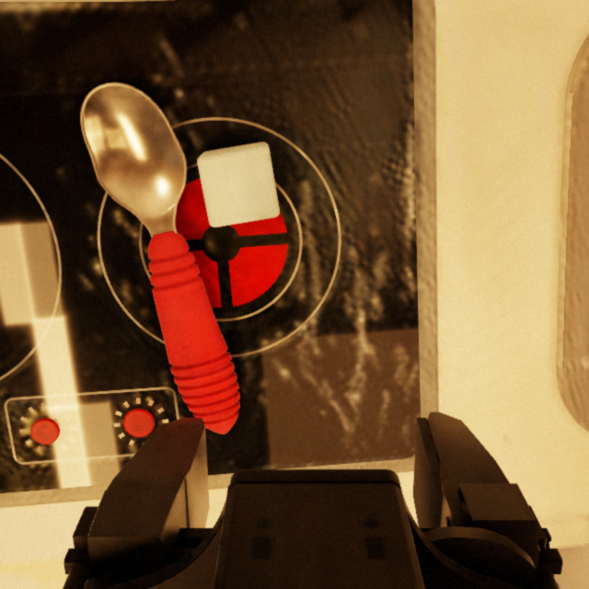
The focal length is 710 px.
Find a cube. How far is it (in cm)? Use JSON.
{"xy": [231, 169], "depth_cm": 23.3}
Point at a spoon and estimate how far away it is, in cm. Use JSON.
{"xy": [123, 164], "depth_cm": 25.4}
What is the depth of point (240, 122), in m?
0.254
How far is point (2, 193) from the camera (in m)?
0.256
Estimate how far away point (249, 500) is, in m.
0.109
